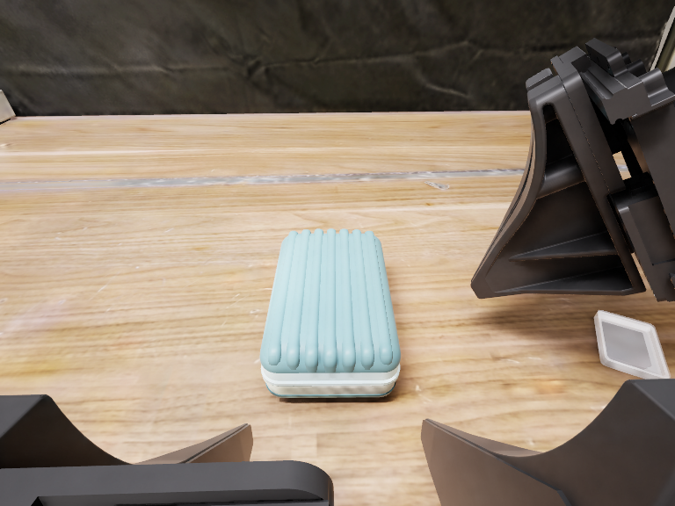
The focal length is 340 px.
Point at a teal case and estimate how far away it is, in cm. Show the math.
Location: (315, 291)
Endpoints: (268, 313), (393, 313)
Apparent size = 393 - 268 = 125 px
True size ≈ 7.2 cm
Depth = focal length × true size / apparent size = 340 × 7.2 / 125 = 19.6 cm
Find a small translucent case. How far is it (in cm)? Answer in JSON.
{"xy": [647, 360], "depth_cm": 21.3}
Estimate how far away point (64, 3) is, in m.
0.522
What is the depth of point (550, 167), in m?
0.150
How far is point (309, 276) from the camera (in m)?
0.216
